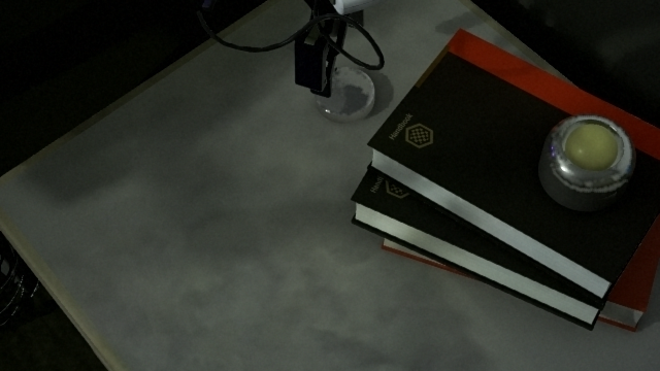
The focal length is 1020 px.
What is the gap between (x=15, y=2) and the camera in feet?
4.67

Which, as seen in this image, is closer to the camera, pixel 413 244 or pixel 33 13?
pixel 413 244

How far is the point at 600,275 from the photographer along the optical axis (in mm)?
822

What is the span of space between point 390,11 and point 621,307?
1.395 ft

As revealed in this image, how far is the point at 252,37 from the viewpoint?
1.12m

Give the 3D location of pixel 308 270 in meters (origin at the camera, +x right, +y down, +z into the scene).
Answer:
(-0.020, 0.082, 0.977)

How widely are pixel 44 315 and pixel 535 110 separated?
2.720 feet

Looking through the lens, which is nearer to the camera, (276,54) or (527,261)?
(527,261)

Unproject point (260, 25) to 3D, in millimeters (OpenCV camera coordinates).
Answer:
(-77, -178, 1132)

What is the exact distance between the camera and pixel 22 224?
1.01 meters

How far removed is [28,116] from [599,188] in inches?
31.32

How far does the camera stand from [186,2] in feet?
4.64

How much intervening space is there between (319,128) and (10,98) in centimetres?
49.8

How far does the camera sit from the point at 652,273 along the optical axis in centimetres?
92.2

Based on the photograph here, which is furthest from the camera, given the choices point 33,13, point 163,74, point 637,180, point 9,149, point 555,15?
point 33,13

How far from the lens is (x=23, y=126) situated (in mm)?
1315

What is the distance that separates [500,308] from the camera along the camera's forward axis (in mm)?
950
